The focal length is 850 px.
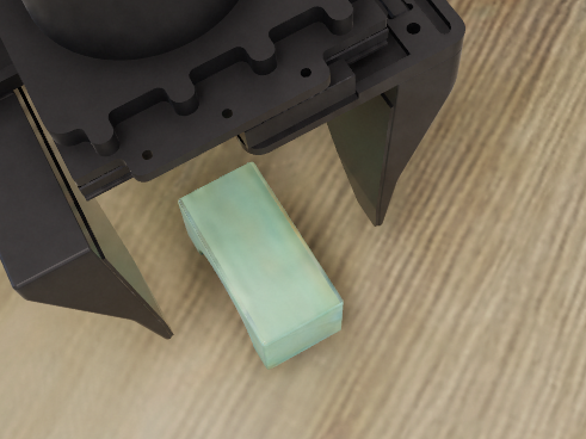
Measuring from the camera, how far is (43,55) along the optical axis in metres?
0.194

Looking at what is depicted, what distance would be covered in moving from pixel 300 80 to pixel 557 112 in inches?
6.78

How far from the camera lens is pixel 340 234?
31.3cm

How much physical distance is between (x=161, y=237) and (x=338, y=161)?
0.073 meters

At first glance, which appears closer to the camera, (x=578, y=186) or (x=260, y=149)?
(x=260, y=149)

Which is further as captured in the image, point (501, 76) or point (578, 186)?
point (501, 76)

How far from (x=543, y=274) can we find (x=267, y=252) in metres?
0.100

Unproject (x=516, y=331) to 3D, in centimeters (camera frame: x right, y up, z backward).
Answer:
(7.6, -3.8, -29.6)

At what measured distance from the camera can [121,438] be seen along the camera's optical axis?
28.2cm

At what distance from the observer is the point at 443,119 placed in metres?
0.332

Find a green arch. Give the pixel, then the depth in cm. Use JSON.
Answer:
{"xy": [220, 218], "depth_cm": 28.4}

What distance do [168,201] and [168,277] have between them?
0.031m

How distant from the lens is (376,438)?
28.1 centimetres

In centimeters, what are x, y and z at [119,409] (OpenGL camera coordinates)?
(-5.9, -6.5, -28.6)

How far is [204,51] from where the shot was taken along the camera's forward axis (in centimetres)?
19.1

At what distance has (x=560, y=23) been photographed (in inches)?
13.79

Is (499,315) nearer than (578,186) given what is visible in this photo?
Yes

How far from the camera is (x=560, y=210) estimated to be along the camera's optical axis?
0.315 metres
